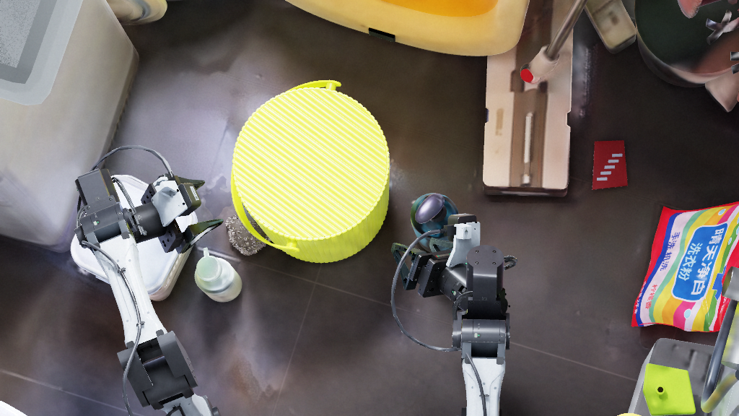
the small red packet longest dimension = 8 centimeters
breadth of the small red packet = 6 centimeters
camera depth of the yellow bucket located at (356, 240) = 347 centimeters
depth of the small red packet = 361 centimeters
